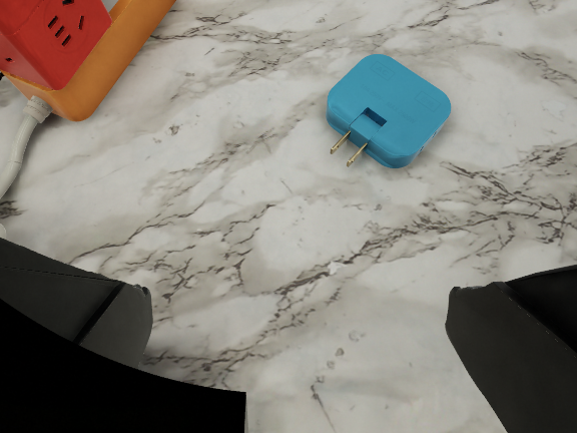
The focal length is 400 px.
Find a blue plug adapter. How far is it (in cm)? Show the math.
Position in the image: (390, 111)
Edge pixels: (336, 84), (422, 150)
Size in the image = √((422 − 336)² + (150 − 84)²) = 108 px
Real size ≈ 6.6 cm
Depth = focal length × real size / size in the image = 400 × 6.6 / 108 = 24.4 cm
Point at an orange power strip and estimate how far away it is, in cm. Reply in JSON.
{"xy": [101, 79], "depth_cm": 25.5}
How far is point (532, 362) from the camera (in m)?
0.076
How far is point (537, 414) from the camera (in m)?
0.075
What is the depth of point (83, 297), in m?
0.076
